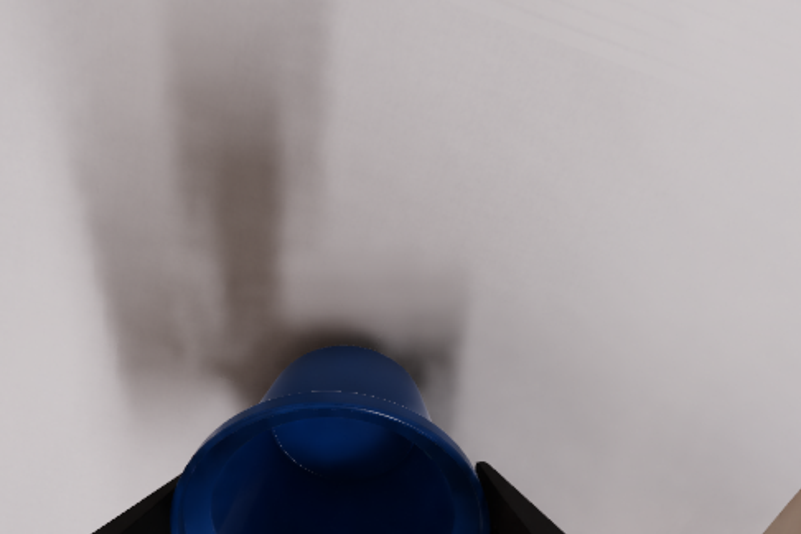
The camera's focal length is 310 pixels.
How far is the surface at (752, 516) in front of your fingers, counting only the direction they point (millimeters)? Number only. 35
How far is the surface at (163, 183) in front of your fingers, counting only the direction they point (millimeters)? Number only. 37
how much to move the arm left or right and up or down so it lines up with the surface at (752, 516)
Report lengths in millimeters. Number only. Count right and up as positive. (183, -59)
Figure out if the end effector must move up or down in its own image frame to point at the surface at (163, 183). up
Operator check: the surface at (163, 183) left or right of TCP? left
